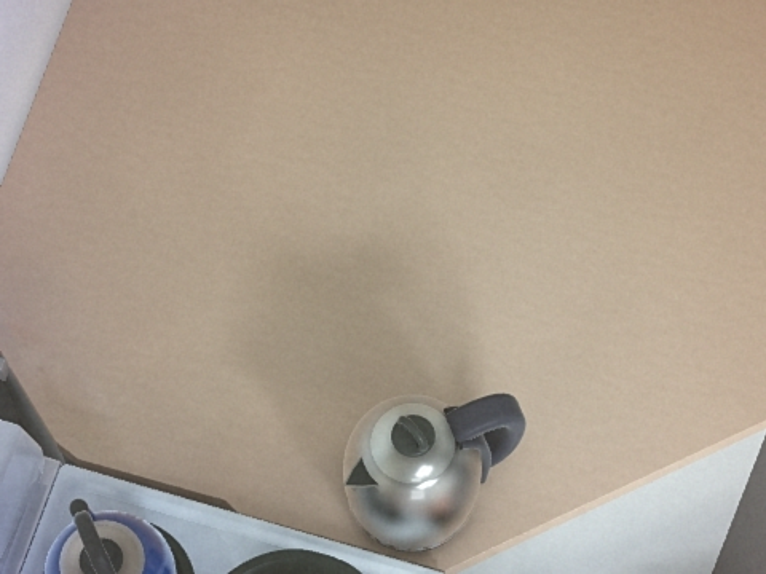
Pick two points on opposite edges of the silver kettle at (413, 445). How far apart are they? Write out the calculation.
True size ≈ 16.7 cm
Edge pixels: (366, 413), (478, 490)
Apparent size = sqrt((478 - 366)^2 + (490 - 413)^2) = 136 px
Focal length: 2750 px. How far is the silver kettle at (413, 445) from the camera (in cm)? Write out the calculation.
Depth = focal length * true size / apparent size = 2750 * 16.7 / 136 = 337.7 cm
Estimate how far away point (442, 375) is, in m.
3.535
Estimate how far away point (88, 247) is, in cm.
358.2
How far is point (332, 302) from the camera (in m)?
3.567
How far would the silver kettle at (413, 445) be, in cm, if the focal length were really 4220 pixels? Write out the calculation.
Depth = focal length * true size / apparent size = 4220 * 16.7 / 136 = 518.2 cm
